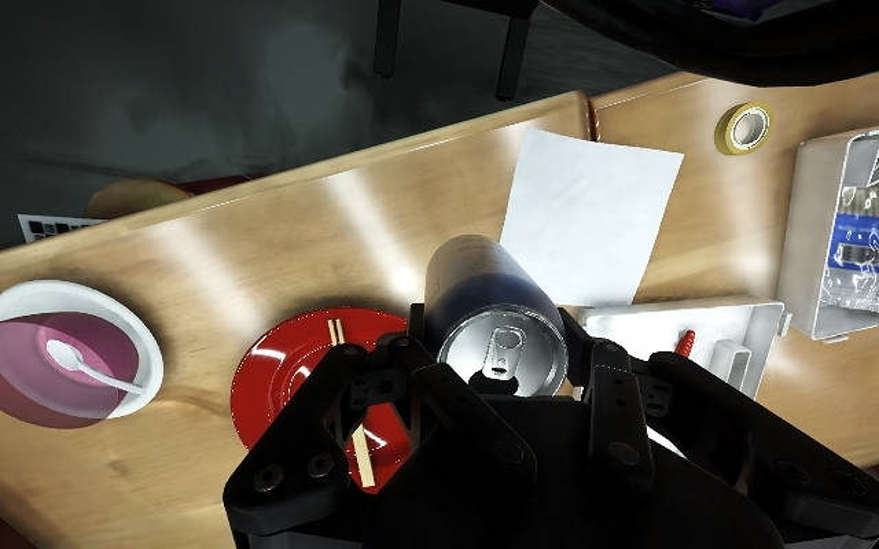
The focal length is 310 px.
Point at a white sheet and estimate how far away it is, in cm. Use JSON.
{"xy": [565, 244], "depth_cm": 31.8}
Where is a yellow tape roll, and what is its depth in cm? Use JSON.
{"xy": [757, 120], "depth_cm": 28.7}
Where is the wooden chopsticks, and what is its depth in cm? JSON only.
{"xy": [367, 474], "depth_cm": 37.3}
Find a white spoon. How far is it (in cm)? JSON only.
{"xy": [72, 358], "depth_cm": 31.1}
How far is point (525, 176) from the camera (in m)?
0.297
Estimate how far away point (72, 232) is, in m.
0.295
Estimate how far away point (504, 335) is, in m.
0.125
